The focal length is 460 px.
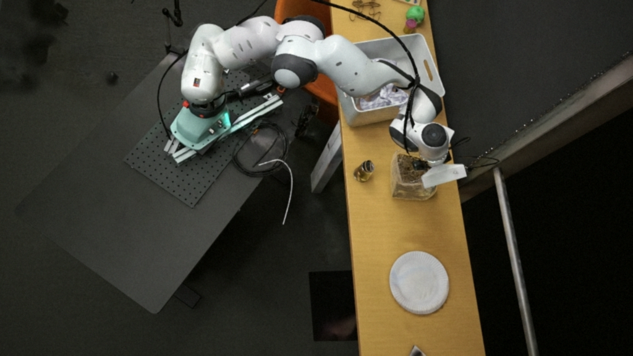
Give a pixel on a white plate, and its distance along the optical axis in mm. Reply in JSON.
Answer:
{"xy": [416, 290], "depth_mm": 1678}

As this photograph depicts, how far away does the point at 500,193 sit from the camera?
166.9 centimetres

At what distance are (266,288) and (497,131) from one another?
4.400 ft

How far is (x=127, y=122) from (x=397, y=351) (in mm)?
1276

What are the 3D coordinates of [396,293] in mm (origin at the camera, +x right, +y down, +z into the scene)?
(288, 415, 1650)

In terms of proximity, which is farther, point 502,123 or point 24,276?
point 24,276

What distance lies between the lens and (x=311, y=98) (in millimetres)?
1851

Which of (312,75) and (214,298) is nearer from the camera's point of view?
(312,75)

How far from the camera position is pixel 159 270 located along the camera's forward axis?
1551 mm

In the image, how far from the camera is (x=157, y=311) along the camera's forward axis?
150.9 centimetres

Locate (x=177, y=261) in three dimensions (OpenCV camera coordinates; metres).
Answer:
(-0.477, 0.286, 1.569)

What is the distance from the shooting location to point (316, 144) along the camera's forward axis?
2.61 m

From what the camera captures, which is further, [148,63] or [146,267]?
[148,63]

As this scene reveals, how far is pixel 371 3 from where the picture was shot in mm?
2059

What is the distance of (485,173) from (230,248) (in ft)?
4.25

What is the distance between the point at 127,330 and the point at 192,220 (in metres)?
0.89

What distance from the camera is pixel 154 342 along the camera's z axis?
2149 mm

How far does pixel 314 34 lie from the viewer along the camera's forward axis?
1200 millimetres
